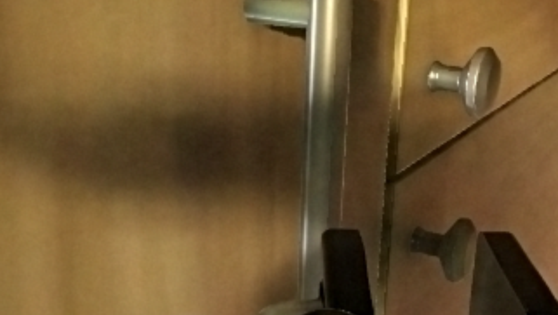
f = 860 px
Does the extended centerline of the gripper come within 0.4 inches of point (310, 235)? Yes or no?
no
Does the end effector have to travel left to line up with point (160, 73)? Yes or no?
yes
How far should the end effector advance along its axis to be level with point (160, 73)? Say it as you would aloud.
two inches
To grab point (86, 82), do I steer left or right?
left
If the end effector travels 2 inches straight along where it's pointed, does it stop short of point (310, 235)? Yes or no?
yes
